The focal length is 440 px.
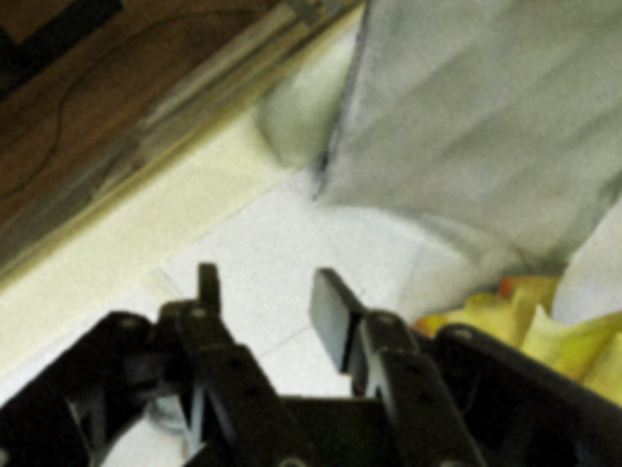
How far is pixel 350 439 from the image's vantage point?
3.47 inches

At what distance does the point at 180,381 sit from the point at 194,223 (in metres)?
0.185

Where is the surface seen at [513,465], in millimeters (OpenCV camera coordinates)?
(43, 54, 120)

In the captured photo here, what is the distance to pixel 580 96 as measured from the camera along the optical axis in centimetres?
32.6

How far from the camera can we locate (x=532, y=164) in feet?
1.102

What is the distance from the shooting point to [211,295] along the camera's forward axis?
13.3 cm

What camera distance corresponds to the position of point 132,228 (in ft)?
0.889

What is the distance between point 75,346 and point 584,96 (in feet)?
1.108

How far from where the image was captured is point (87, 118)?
1.041 m

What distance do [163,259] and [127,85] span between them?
930 mm

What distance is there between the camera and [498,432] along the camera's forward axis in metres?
0.131

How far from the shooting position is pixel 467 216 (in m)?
0.343

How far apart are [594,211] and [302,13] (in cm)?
24.9

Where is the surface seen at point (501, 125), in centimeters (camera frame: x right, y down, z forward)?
(11.0, -6.9, 31.7)

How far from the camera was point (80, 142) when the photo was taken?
105.6 cm

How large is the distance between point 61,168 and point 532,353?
1.123 meters

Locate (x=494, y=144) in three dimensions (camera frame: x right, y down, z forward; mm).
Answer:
(107, -58, 322)
